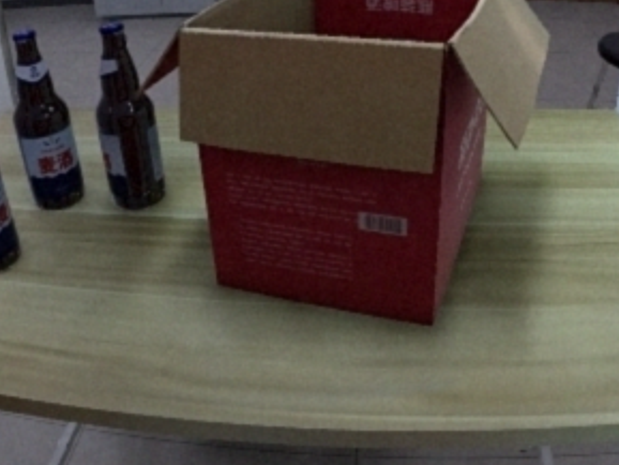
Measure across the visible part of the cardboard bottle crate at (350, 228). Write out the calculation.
True span: about 34.9 cm
Opposite edges: (143, 81), (483, 149)
Span in the image = sqrt((483 - 143)^2 + (149 - 81)^2) = 347 px
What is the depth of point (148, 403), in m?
0.532
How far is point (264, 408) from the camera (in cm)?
52.7
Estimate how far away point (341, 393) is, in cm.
53.8
